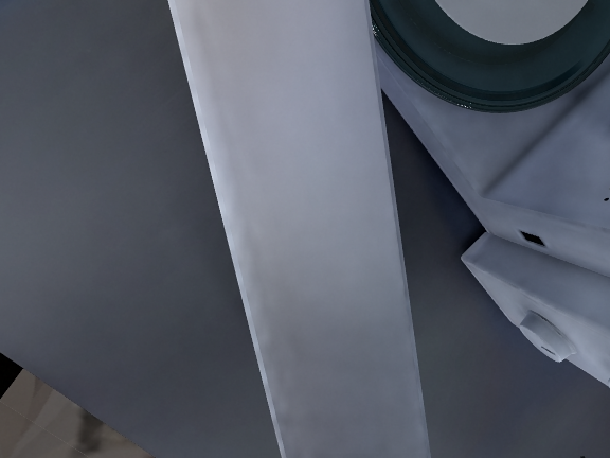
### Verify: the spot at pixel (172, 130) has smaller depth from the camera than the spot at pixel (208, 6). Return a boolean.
False

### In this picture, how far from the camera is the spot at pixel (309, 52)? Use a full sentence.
From the lens, the spot at pixel (309, 52) is about 81 mm away.

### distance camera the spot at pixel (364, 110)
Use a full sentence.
The camera is separated from the spot at pixel (364, 110) by 86 mm.

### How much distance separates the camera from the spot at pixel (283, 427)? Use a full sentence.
The spot at pixel (283, 427) sits 96 mm from the camera.

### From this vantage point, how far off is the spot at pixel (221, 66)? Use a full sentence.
The camera sees the spot at pixel (221, 66) at a depth of 78 mm.

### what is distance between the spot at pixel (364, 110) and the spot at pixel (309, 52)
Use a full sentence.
The segment joining the spot at pixel (364, 110) and the spot at pixel (309, 52) has a length of 15 mm.

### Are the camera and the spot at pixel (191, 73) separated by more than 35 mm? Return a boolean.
True

